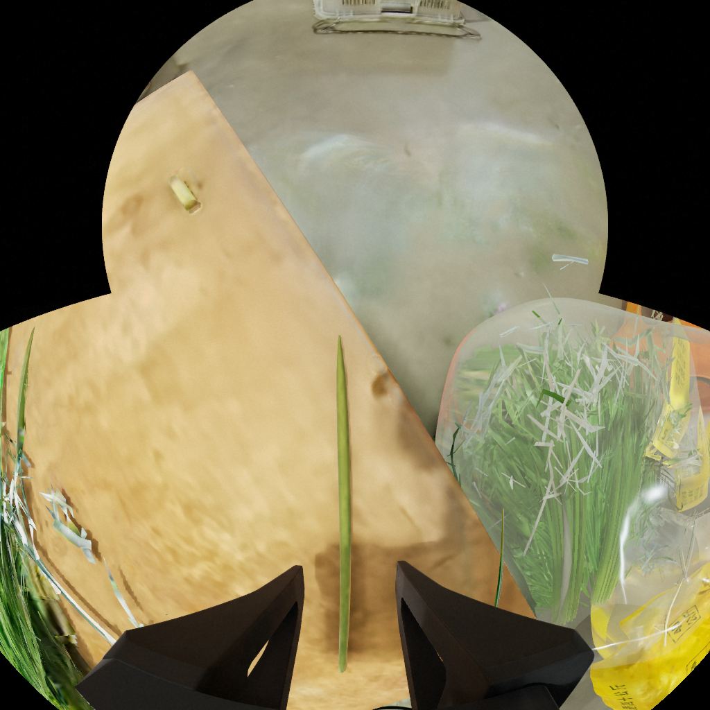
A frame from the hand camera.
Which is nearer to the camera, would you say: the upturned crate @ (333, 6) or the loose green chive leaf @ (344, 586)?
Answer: The loose green chive leaf, I think.
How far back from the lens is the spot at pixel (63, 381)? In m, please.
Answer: About 0.116 metres from the camera.
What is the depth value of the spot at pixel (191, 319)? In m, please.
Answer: Estimated at 0.120 metres.
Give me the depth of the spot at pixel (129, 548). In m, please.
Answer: Somewhere near 0.109 metres.
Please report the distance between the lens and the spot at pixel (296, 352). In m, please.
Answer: That's 0.120 metres.
